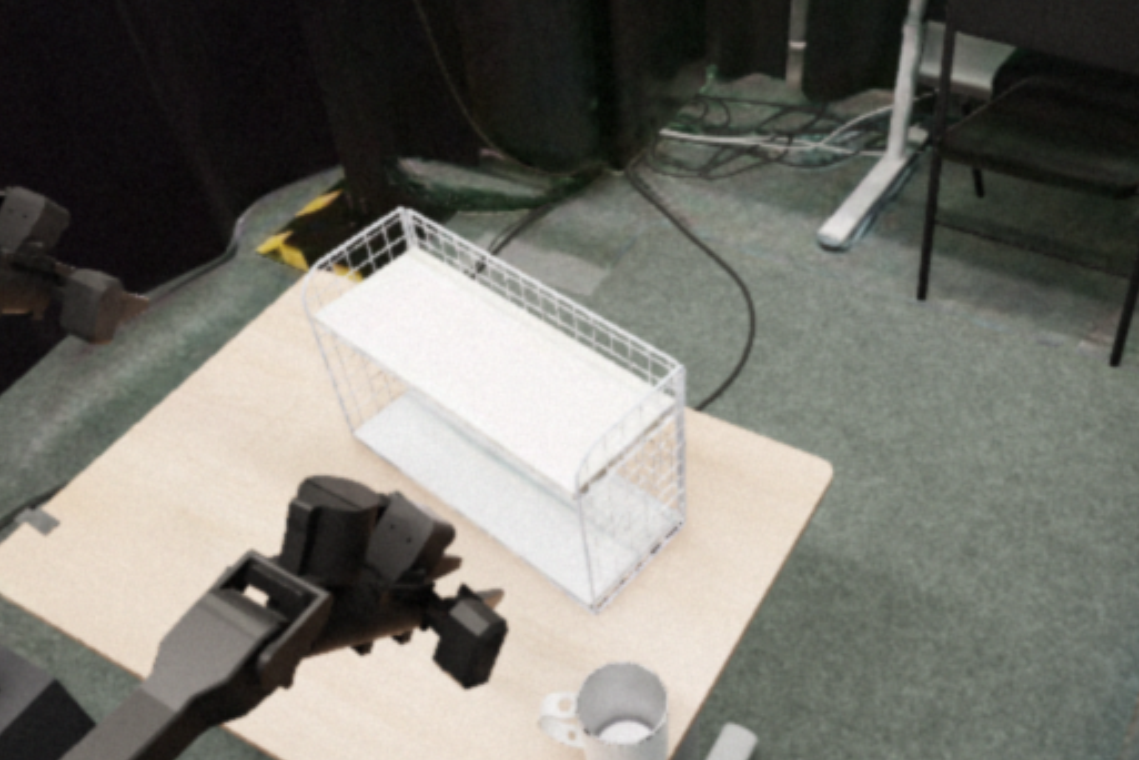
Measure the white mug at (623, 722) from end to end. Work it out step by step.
True size ≈ 10.6 cm
Opposite edges: (579, 687), (665, 756)
Size in the image = √((665 - 579)² + (756 - 687)²) = 110 px
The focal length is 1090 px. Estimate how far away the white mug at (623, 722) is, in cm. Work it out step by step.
Depth = focal length · true size / size in the image = 1090 · 10.6 / 110 = 105.0 cm
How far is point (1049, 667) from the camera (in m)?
1.840
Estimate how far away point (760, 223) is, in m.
2.648
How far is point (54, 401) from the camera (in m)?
2.351
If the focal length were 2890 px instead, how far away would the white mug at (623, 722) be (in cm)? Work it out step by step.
Depth = focal length · true size / size in the image = 2890 · 10.6 / 110 = 278.5 cm
